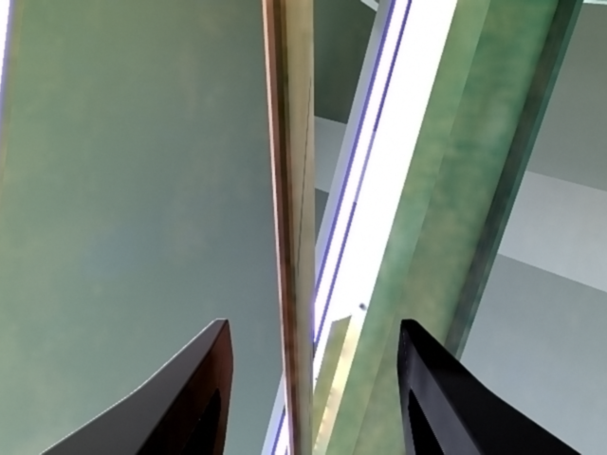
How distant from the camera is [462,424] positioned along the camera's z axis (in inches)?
2.57

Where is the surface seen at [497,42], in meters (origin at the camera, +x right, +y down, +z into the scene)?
(0.223, -0.213, 0.560)

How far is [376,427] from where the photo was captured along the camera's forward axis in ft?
2.195

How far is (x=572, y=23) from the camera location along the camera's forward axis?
69.7 centimetres

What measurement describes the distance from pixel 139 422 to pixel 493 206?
758 millimetres

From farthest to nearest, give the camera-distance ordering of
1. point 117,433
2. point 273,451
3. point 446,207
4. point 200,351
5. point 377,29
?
point 273,451
point 377,29
point 446,207
point 200,351
point 117,433

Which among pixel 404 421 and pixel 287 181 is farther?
pixel 404 421

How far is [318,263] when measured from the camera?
3.892 ft

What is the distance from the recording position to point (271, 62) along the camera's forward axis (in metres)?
0.065

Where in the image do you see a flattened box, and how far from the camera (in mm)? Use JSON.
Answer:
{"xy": [280, 25], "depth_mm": 63}

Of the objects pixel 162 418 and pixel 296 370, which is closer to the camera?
pixel 162 418

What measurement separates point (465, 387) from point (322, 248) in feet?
3.616

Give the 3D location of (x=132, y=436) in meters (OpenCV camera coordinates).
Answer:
(-0.022, 0.027, 0.063)

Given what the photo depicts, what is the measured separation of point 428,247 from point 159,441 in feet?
1.844

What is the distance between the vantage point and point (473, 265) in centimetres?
77.4

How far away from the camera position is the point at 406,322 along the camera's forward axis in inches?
4.06

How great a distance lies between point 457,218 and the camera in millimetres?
652
